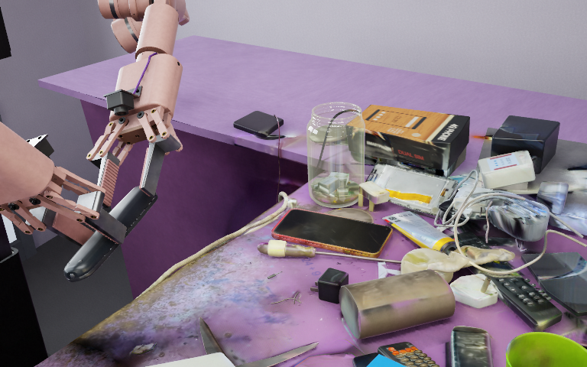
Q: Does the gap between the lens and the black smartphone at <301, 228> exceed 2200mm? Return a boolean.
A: False
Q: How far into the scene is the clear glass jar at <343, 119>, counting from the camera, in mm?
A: 915mm
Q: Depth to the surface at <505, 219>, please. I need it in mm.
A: 846mm
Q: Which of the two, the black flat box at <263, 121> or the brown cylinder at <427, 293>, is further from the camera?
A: The black flat box
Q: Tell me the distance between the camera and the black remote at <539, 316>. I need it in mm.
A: 712mm
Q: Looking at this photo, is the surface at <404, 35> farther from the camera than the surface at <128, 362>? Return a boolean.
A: True
